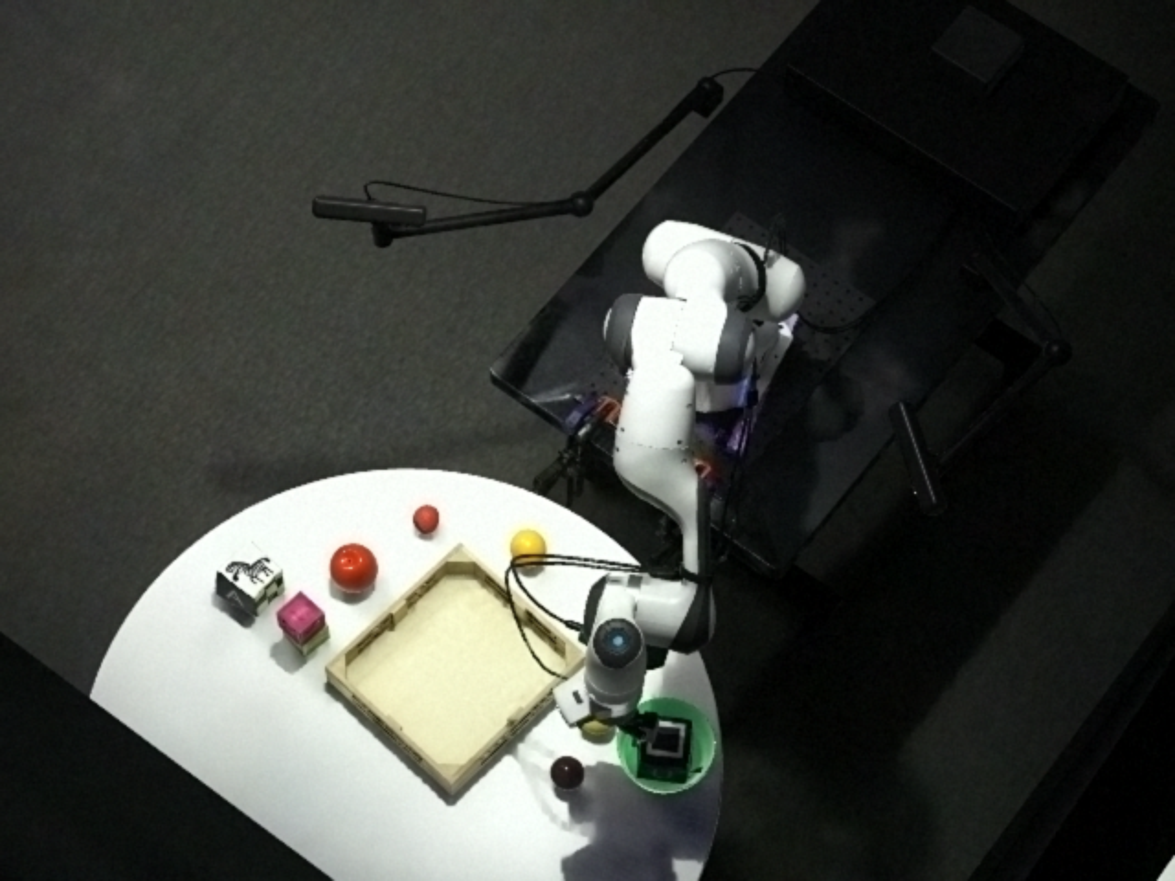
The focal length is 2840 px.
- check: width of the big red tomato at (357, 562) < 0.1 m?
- yes
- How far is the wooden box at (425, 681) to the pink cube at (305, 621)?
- 0.2 m
